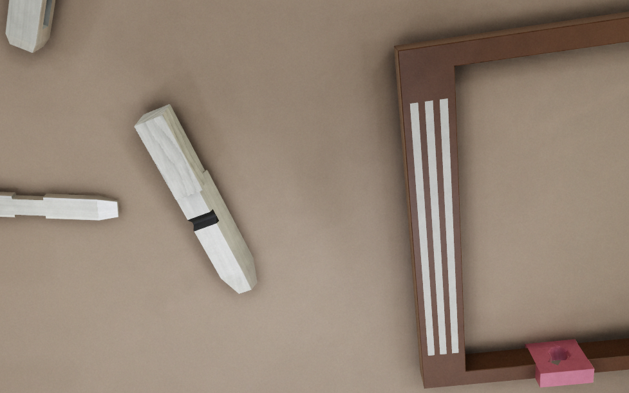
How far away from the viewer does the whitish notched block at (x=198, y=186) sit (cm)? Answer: approximately 21.3 cm
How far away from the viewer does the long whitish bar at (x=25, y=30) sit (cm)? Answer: approximately 19.0 cm
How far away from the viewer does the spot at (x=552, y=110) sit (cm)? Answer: approximately 21.8 cm
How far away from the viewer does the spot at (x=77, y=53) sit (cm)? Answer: approximately 20.5 cm
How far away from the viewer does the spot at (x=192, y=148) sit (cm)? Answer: approximately 22.0 cm
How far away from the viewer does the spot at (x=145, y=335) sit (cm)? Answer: approximately 26.0 cm
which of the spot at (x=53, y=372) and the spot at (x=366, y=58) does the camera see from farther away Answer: the spot at (x=53, y=372)
